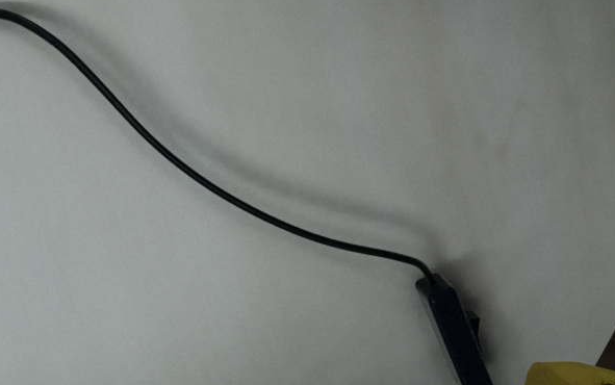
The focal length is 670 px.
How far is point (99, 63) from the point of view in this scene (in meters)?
0.294

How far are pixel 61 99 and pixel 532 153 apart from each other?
218 millimetres

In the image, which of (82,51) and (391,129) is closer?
(82,51)

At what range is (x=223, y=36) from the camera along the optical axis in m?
0.298

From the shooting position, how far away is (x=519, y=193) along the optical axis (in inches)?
13.00

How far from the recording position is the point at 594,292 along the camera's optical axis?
13.60 inches

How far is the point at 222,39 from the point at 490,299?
18.0 cm

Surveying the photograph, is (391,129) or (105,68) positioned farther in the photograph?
(391,129)

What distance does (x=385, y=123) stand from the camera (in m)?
0.315

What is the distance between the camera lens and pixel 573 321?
0.347 metres

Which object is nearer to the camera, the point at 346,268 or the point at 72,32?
the point at 72,32

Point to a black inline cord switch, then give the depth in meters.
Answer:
(452, 324), 0.312 meters

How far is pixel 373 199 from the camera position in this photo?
0.322m

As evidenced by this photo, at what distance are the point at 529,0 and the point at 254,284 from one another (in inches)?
7.02

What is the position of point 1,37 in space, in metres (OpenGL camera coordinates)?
(-0.135, 0.069, -0.286)

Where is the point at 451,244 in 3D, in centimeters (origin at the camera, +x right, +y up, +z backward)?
(6.8, -2.5, -33.1)

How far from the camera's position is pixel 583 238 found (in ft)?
1.112

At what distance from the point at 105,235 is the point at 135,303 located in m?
0.037
